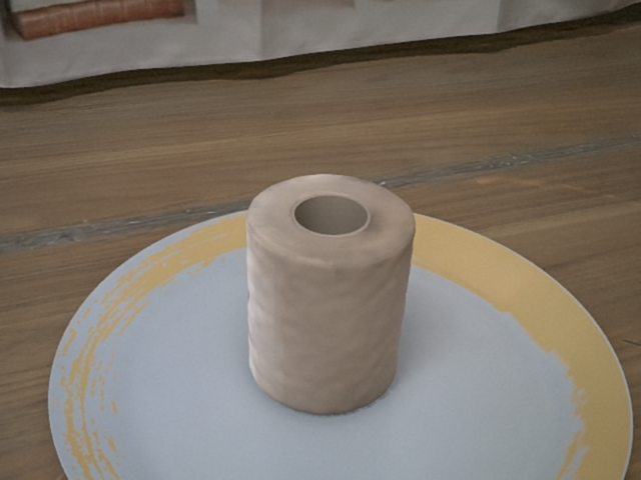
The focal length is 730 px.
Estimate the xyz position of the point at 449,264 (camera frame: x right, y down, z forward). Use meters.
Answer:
(0.074, 0.014, 0.420)

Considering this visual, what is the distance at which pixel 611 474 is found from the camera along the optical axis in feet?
0.952

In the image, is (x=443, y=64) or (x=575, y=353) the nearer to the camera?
(x=575, y=353)

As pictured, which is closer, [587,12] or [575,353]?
[575,353]

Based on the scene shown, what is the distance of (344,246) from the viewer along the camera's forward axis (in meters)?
0.288

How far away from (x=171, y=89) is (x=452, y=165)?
0.837 ft

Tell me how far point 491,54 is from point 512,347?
440mm

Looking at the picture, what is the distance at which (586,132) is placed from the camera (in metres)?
0.588

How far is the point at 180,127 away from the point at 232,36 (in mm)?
106

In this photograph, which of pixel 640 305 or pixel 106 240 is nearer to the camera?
pixel 640 305

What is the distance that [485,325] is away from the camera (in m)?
0.383

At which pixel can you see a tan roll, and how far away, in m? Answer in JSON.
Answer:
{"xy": [315, 306], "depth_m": 0.291}

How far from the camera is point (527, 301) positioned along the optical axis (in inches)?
15.35

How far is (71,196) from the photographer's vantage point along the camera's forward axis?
1.568 feet

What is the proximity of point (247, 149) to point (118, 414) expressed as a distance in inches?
10.48

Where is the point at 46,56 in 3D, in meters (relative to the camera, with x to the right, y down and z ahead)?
(-0.215, -0.144, 0.573)

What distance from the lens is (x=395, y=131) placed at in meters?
0.577

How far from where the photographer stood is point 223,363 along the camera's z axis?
0.352 metres
